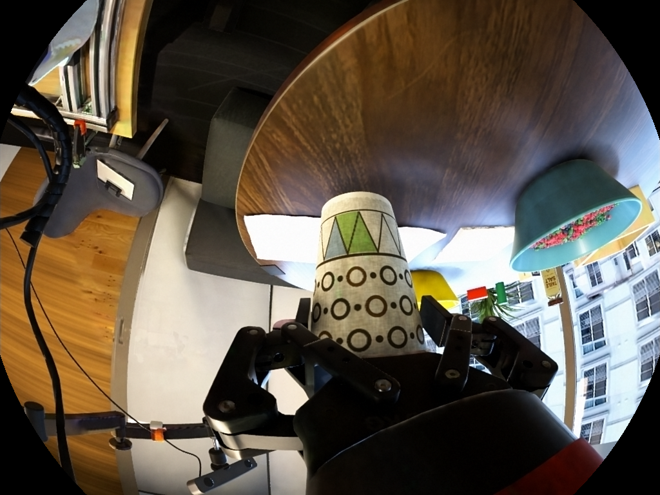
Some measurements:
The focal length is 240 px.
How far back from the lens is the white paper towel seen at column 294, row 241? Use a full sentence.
The scene depth at the white paper towel seen at column 294, row 241 is 29.5 centimeters.
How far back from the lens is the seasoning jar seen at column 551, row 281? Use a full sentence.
The scene depth at the seasoning jar seen at column 551, row 281 is 40.0 centimeters.
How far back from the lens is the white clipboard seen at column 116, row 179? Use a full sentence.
The scene depth at the white clipboard seen at column 116, row 179 is 87.7 centimeters.
